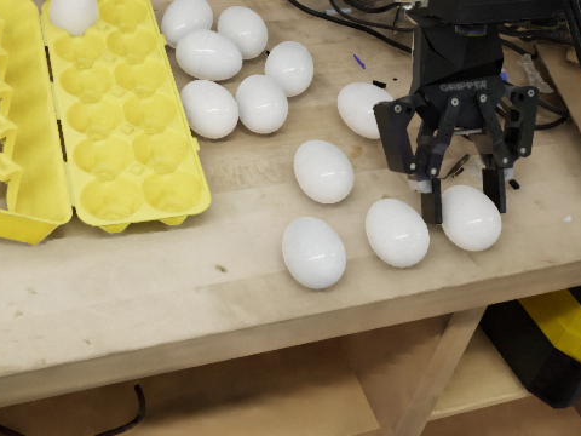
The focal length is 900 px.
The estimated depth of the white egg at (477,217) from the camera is 72 centimeters.
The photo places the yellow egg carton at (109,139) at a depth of 73 centimeters.
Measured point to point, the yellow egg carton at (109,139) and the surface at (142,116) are 6 centimeters apart.
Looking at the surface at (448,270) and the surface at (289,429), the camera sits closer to the surface at (448,270).
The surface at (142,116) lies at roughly 78 centimeters from the camera.
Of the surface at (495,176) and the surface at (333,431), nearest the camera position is the surface at (495,176).
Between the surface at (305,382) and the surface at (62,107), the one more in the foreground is the surface at (62,107).
